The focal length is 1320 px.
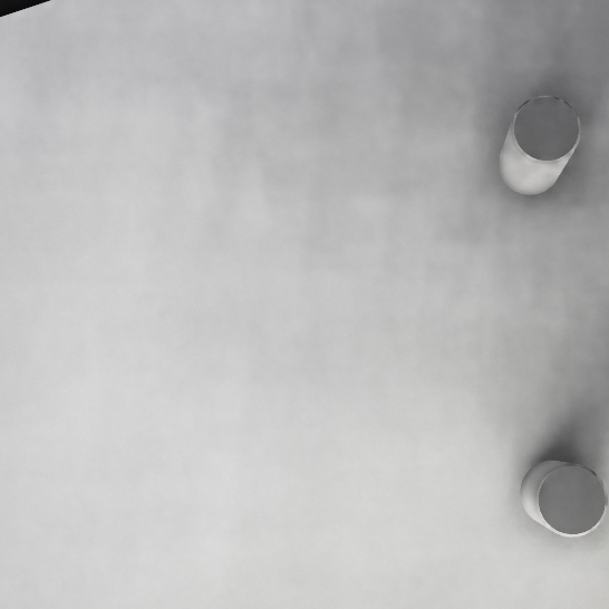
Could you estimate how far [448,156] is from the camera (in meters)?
0.16

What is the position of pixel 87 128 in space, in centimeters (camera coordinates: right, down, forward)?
(-2.7, -2.2, 16.3)

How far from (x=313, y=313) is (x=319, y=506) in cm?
2.3

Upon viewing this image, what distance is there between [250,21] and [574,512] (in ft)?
0.23

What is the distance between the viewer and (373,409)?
0.16 metres

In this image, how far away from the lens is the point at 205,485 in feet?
0.52

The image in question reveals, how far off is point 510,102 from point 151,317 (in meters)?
0.05

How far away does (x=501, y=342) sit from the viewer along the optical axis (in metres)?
0.16

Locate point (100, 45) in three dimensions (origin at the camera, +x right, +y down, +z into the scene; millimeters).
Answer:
(-25, -32, 164)

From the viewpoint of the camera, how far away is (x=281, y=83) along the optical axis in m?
0.16

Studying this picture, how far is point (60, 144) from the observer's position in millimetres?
163

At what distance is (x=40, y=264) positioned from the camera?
0.16 metres

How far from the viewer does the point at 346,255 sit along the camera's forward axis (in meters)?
0.16

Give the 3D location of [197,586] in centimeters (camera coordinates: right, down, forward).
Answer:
(-1.2, 3.3, 15.6)

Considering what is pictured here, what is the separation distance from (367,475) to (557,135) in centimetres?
4.6

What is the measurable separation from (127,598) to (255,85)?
63 mm

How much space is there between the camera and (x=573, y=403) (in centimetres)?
15.5

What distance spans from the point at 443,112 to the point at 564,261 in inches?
0.93
